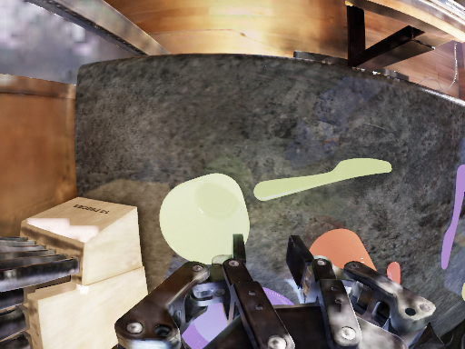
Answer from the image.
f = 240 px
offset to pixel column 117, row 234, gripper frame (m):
0.15 to the left, 0.03 down and 0.07 forward
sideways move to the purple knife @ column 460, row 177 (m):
0.31 to the right
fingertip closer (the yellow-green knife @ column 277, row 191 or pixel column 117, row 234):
yellow-green knife @ column 277, row 191
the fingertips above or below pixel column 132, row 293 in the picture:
above
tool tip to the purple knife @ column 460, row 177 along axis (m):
0.07
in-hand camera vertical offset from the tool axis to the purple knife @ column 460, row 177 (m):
0.03 up
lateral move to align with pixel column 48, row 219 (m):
0.22 to the left
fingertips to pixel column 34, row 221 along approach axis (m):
0.03
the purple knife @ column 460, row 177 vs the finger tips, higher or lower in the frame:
higher
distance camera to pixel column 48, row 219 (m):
0.20
